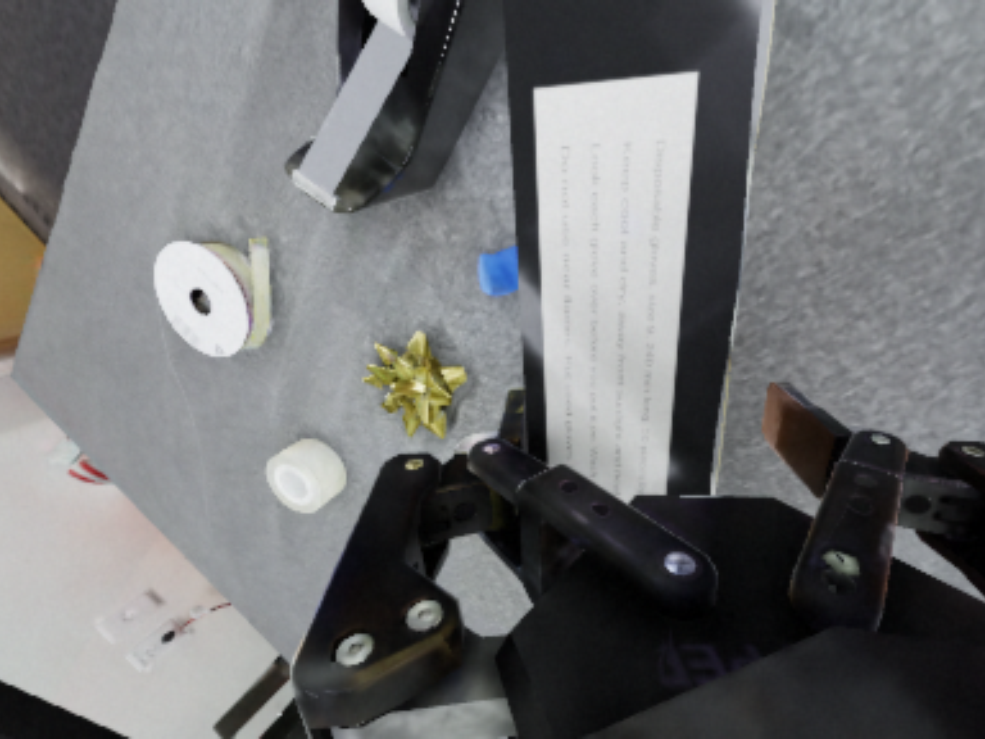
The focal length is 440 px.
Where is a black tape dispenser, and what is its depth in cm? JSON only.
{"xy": [409, 144], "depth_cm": 20.5}
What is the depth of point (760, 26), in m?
0.09
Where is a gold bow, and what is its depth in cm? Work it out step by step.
Pixel: (427, 396)
Edges: (389, 413), (435, 359)
Apparent size = √((435 − 389)² + (413 − 359)²) = 71 px
Actual size ≈ 4.6 cm
Distance from the camera = focal length × actual size / apparent size = 440 × 4.6 / 71 = 28.5 cm
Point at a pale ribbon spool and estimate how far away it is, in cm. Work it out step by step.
Pixel: (193, 296)
Edges: (212, 241), (216, 356)
Apparent size = √((216 − 212)² + (356 − 241)²) = 115 px
Actual size ≈ 8.2 cm
Distance from the camera = focal length × actual size / apparent size = 440 × 8.2 / 115 = 31.4 cm
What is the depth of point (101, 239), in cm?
34.8
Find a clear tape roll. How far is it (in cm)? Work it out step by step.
Pixel: (321, 473)
Edges: (277, 496), (335, 452)
Apparent size = √((335 − 277)² + (496 − 452)²) = 73 px
Actual size ≈ 5.9 cm
Distance from the camera = focal length × actual size / apparent size = 440 × 5.9 / 73 = 35.6 cm
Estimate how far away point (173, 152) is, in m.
0.30
